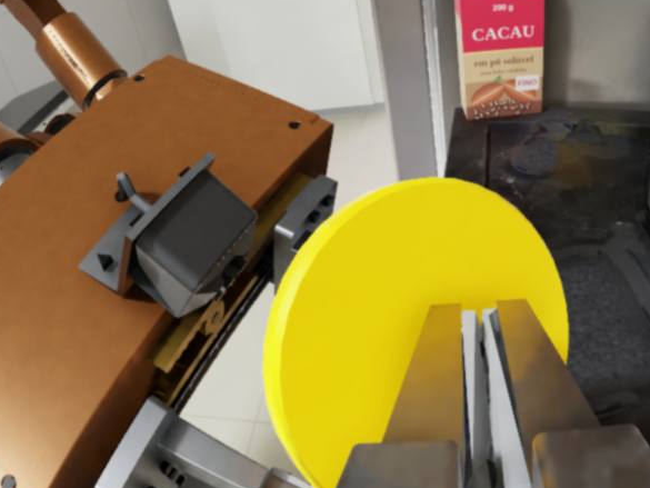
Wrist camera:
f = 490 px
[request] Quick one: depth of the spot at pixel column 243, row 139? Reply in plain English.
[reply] I'd estimate 16.1 centimeters.
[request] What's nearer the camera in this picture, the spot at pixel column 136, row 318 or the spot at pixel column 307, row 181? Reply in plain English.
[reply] Closer: the spot at pixel column 136, row 318
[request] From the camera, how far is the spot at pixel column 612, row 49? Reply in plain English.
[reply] About 46.7 centimeters.
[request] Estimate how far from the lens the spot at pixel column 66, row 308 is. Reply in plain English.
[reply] It's roughly 11.9 centimeters from the lens.
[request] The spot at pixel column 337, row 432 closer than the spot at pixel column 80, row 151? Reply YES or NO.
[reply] YES
